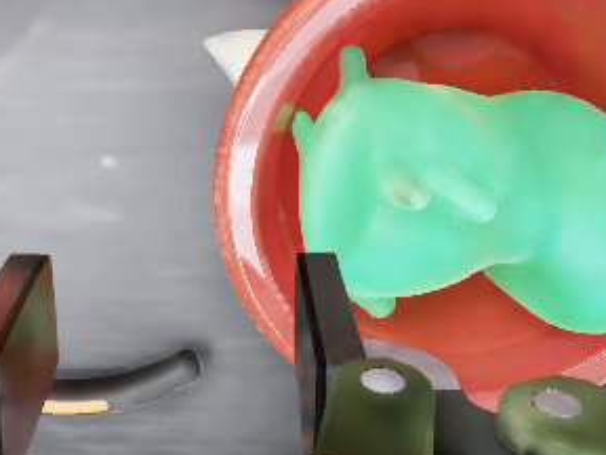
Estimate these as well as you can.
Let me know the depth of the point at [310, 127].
That's 267 mm.
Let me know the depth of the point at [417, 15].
That's 279 mm.
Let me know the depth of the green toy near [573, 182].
That's 259 mm.
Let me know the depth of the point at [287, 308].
That's 279 mm.
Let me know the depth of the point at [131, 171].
That's 309 mm.
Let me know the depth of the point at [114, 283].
That's 327 mm.
